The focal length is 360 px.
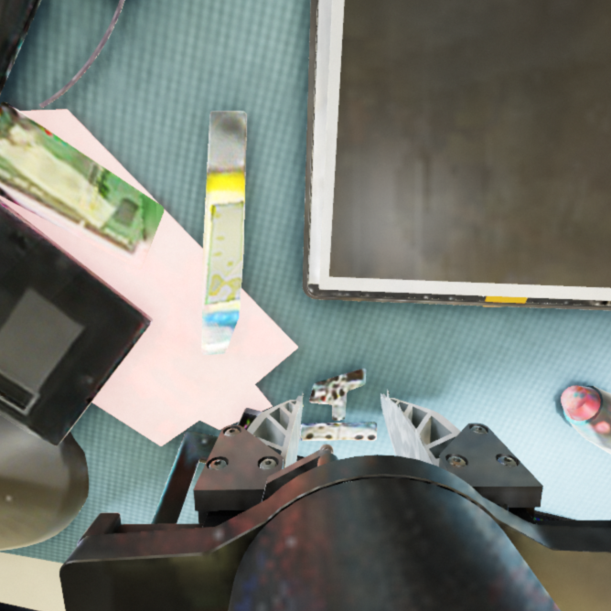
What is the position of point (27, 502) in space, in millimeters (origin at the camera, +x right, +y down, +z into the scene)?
(-166, 118, 219)

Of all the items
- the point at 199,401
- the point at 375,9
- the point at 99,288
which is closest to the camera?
the point at 375,9

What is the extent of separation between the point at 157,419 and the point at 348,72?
19.2cm

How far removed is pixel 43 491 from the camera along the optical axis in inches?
8.57

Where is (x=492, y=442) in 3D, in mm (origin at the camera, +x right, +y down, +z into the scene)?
(60, 44, 112)

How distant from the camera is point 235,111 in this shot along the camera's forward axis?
5.78 inches

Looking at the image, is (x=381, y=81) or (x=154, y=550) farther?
(x=381, y=81)

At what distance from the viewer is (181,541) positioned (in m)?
0.082

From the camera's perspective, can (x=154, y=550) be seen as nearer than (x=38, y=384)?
Yes

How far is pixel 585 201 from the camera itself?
14.7 centimetres

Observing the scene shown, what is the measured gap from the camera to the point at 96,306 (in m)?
0.168

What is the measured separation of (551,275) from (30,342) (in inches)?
9.69

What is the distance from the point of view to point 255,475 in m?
0.099

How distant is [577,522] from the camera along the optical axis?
91 mm

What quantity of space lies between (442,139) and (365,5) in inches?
2.14

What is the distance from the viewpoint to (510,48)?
130 mm

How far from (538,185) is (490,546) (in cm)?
14.1
